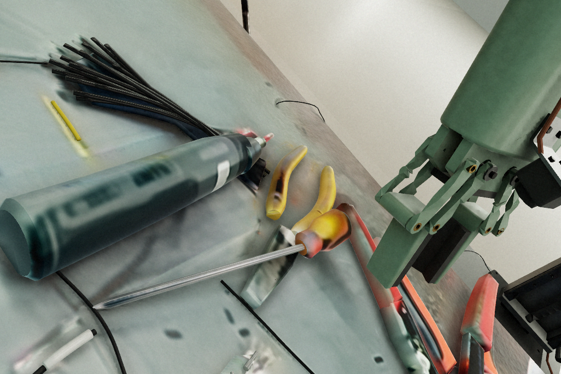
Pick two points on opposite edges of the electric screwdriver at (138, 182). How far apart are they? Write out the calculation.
Real span ~ 15.8 cm
Edges: (2, 249), (240, 133)
Span in the image = sqrt((240 - 2)**2 + (249 - 133)**2) = 265 px
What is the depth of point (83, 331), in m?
0.190
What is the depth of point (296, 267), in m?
0.289
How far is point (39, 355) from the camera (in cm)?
17.5
